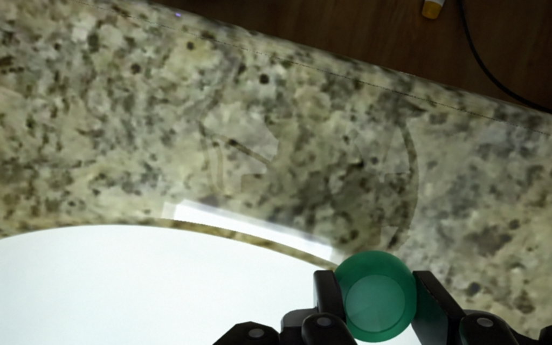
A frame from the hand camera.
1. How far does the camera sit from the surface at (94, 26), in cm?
19.2 cm
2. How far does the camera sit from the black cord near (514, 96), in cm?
74.0 cm
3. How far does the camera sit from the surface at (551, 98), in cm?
99.8 cm
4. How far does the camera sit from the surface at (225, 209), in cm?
20.4 cm
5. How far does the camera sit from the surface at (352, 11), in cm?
97.6 cm
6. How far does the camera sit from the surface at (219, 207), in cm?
20.4 cm
